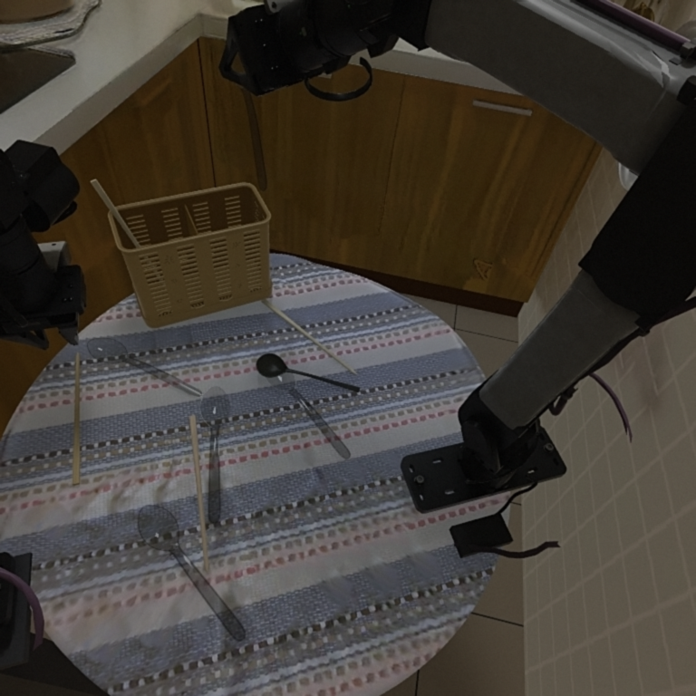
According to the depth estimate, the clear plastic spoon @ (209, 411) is sixty-seven centimetres from the camera.
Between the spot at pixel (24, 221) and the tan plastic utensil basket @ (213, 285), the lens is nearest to the spot at pixel (24, 221).
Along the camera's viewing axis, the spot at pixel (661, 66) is twenty-seven centimetres out.
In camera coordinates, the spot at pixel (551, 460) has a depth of sixty-four centimetres.
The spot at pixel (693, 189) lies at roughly twenty-seven centimetres from the camera.
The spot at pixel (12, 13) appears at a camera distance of one hundred ten centimetres.
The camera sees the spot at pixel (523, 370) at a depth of forty-six centimetres.
